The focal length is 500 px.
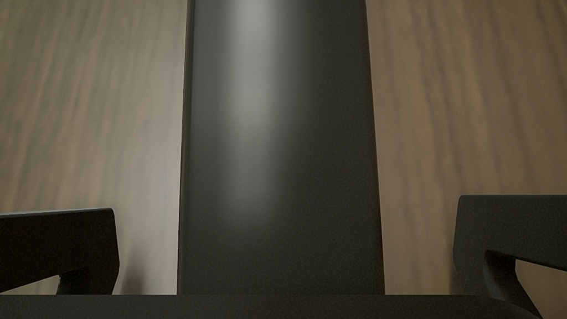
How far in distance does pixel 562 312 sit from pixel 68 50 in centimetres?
14.0

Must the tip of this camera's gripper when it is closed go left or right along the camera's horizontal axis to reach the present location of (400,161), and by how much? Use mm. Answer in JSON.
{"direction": "right", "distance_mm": 29}

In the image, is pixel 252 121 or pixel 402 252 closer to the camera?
pixel 252 121

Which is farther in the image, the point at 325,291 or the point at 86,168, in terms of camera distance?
the point at 86,168

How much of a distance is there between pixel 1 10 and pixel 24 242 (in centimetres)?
10.3

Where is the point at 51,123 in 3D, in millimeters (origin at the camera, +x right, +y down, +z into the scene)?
(-60, -9, 128)

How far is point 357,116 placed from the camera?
3.00 inches

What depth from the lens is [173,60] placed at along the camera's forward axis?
136 millimetres

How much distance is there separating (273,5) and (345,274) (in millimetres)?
43

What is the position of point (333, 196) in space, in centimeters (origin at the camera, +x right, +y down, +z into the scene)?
(0.7, 0.6, 7.3)

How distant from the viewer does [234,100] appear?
76 mm

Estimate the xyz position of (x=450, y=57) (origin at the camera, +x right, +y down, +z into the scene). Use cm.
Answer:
(4.6, -2.8, 13.6)

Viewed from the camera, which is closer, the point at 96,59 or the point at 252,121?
the point at 252,121

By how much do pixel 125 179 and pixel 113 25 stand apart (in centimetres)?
4.7

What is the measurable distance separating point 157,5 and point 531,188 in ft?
0.37

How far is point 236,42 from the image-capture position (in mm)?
78

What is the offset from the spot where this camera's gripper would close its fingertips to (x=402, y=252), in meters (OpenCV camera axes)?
(0.027, 0.006, 0.013)

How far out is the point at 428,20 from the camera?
141mm

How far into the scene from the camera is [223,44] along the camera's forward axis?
7.8 cm

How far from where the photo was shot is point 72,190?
121 millimetres

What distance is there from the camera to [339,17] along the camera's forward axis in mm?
79

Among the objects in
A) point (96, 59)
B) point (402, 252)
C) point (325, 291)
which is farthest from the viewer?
point (96, 59)

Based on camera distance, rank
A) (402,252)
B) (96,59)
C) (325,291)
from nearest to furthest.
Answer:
1. (325,291)
2. (402,252)
3. (96,59)

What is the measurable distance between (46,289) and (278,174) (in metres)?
0.07

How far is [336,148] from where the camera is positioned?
75mm

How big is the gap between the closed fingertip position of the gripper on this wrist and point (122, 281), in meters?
0.04

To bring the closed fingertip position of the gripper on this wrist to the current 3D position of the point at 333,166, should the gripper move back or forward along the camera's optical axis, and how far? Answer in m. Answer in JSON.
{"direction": "back", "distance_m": 0.028}
